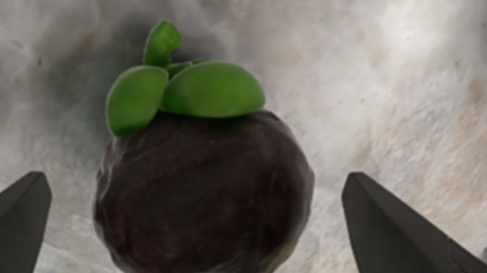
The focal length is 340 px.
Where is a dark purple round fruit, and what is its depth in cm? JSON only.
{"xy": [189, 229], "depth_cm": 6.6}
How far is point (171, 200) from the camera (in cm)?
6.8
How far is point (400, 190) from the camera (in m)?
0.139
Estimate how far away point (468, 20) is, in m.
0.097
